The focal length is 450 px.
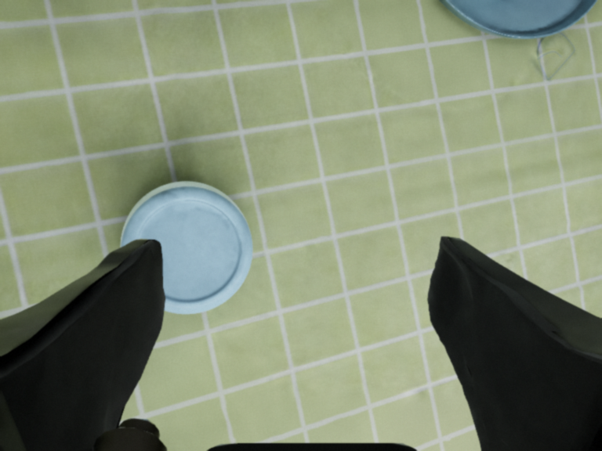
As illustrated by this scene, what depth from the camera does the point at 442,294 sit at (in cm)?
12.0

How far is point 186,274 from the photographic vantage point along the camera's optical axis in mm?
200

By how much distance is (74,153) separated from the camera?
0.264 metres

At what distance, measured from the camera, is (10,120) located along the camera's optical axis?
0.255 metres

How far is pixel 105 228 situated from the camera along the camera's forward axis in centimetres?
26.8

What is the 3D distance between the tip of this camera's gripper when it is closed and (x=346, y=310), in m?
0.188

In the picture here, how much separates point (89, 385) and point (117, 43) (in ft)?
0.789

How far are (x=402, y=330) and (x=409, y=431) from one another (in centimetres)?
7.1

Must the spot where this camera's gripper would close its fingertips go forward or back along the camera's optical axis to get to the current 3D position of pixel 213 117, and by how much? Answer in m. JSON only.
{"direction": "forward", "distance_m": 0.157}

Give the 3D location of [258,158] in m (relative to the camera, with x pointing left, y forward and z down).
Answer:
(0.027, 0.291, -0.043)

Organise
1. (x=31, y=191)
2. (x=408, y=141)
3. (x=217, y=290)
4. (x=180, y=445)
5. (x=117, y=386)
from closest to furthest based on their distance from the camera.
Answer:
1. (x=117, y=386)
2. (x=217, y=290)
3. (x=31, y=191)
4. (x=180, y=445)
5. (x=408, y=141)

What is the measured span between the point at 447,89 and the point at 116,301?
11.53 inches

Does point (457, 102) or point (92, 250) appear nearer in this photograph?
point (92, 250)

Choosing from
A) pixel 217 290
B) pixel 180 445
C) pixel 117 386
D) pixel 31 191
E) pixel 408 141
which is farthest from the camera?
pixel 408 141

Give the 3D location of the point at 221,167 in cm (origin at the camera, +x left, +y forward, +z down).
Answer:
(5.0, 28.5, -3.6)

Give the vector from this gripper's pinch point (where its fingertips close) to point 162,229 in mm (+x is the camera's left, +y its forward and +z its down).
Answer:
(61, 70, -9)

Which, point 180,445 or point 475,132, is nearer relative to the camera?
point 180,445

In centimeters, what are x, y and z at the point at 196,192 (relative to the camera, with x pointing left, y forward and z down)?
(4.6, 20.0, -1.5)

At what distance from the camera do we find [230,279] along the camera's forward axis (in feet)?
0.668

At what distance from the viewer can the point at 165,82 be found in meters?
0.276

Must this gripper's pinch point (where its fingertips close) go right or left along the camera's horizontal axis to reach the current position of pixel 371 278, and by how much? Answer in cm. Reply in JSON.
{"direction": "right", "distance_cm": 4.8}

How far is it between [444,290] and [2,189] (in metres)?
0.250

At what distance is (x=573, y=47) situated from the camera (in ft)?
1.154

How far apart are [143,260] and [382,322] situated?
0.232 m

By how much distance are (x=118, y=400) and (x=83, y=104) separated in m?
0.215

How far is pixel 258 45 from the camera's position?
0.952ft

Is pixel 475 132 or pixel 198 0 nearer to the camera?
pixel 198 0
